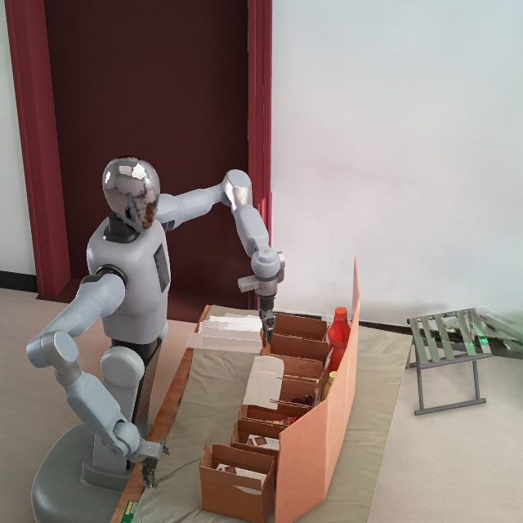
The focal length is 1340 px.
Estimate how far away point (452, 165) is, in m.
5.21
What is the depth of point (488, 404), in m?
5.44
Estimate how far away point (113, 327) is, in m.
4.27
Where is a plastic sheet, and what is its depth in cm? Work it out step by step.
Pixel: (261, 385)
Endpoints: (248, 378), (281, 385)
Size in the image = √((281 - 248)² + (385 - 378)²) = 34 px
Actual size ≈ 11.1 cm
Distance = focal length × actual size / size in the image = 1340 × 11.1 / 34 = 437.5 cm
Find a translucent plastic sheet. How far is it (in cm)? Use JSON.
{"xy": [214, 328], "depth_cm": 500.0}
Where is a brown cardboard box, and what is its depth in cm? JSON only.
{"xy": [281, 341], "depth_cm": 470.0}
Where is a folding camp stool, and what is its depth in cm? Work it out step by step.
Pixel: (420, 352)
Endpoints: (441, 313), (457, 408)
Size in the image = √((457 - 441)² + (408 - 313)²) = 96 px
Actual size ≈ 39.4 cm
Distance = focal length × actual size / size in the image = 1340 × 39.4 / 96 = 550.0 cm
